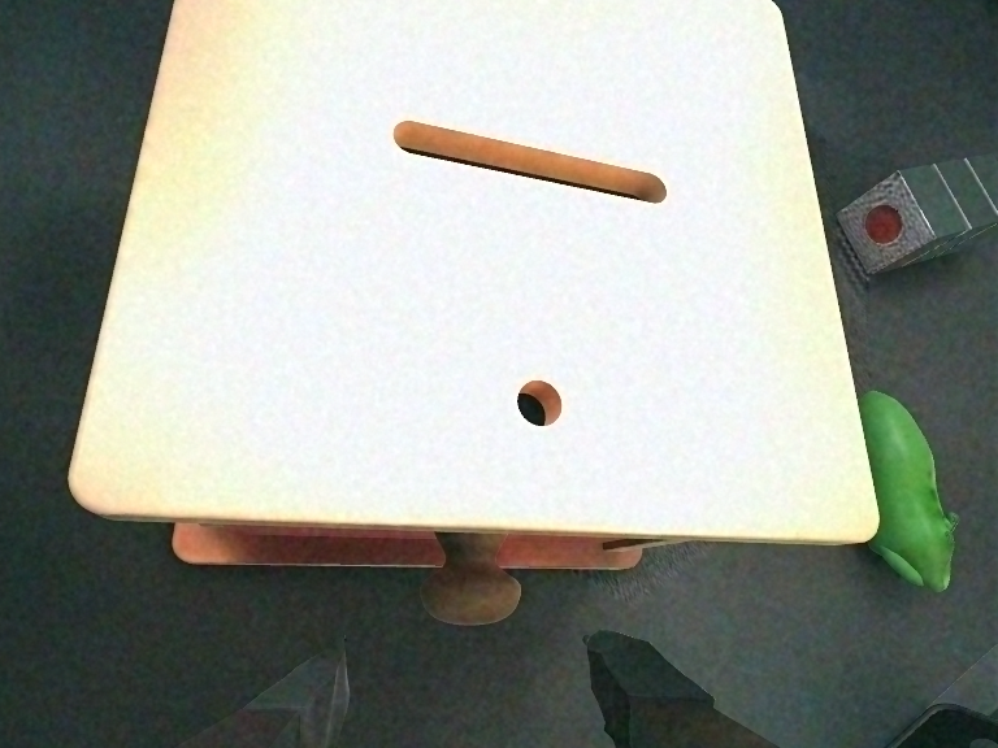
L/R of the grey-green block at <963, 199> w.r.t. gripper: right
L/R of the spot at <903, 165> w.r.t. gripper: right
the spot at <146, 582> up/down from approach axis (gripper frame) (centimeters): 1.0 down
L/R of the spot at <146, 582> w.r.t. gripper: left
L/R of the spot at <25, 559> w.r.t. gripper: left
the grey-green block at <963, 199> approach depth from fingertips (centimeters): 19.1
